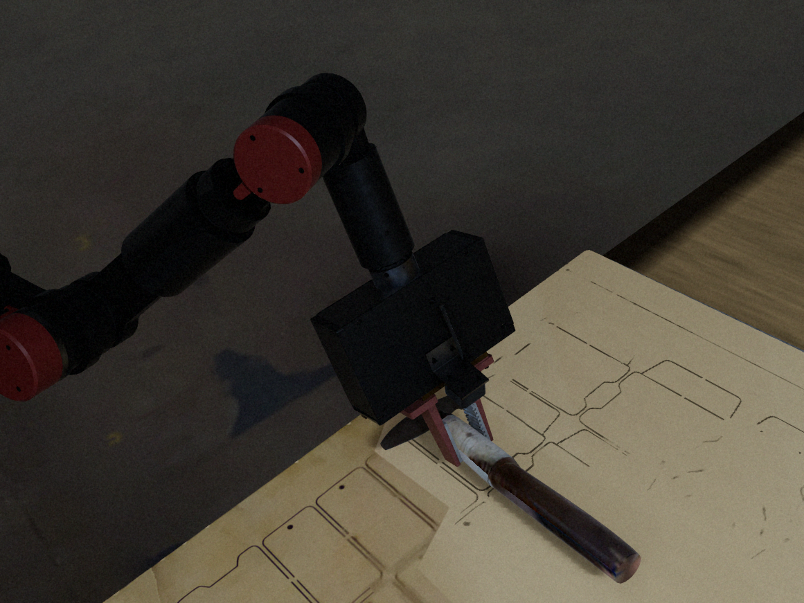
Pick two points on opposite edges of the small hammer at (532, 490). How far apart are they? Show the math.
Physical size ≈ 2.6 cm
Opposite edges: (519, 507), (540, 481)
Apparent size = sqrt((540 - 519)^2 + (507 - 481)^2) = 33 px
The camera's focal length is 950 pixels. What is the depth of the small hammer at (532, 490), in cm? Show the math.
Depth = focal length * physical size / apparent size = 950 * 2.6 / 33 = 74.8 cm
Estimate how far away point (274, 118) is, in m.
0.584
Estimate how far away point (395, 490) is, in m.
0.829
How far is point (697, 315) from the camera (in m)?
0.930
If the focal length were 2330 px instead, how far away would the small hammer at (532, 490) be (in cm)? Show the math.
Depth = focal length * physical size / apparent size = 2330 * 2.6 / 33 = 183.6 cm
